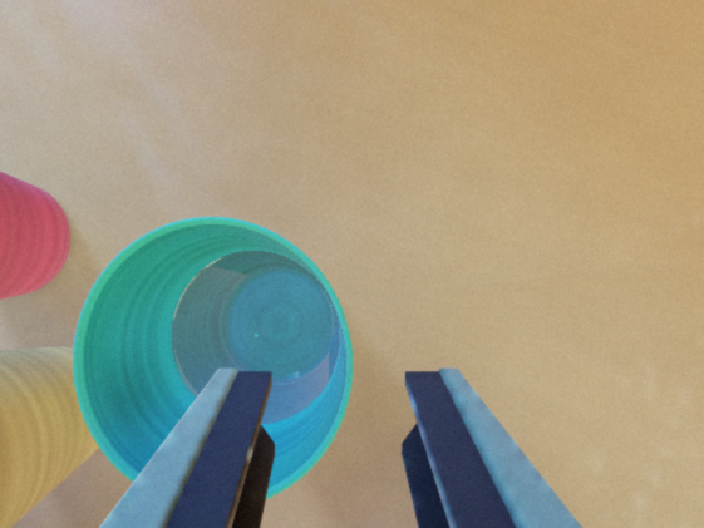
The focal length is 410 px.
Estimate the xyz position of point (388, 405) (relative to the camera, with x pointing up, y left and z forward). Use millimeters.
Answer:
(-64, -16, 187)

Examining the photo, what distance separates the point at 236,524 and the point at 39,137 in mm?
219

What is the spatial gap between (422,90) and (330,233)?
7.8 centimetres

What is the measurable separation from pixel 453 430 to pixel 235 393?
4.2 cm

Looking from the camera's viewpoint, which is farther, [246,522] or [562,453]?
[562,453]

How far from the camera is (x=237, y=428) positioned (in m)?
0.071

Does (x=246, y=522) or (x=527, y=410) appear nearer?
(x=246, y=522)

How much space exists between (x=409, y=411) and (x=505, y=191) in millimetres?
108

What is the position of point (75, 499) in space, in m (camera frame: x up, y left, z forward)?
(-0.115, 0.134, 0.195)

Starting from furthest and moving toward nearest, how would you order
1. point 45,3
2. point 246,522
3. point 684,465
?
point 45,3
point 684,465
point 246,522

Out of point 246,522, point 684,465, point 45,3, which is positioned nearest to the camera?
point 246,522

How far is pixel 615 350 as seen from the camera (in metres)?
0.181

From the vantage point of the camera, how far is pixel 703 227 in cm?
18.0

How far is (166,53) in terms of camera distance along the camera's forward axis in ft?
0.644

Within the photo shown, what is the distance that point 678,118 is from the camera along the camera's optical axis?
0.596 feet

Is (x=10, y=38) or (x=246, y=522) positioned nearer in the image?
(x=246, y=522)

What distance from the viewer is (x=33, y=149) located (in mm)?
199

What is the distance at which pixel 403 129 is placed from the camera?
189 mm

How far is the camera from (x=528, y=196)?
18.5cm

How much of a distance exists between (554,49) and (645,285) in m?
0.111

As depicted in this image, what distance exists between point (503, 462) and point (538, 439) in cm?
14.0

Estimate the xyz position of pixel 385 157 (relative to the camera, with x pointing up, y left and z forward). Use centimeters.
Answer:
(4.9, -1.5, 18.9)

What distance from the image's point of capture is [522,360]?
184 millimetres
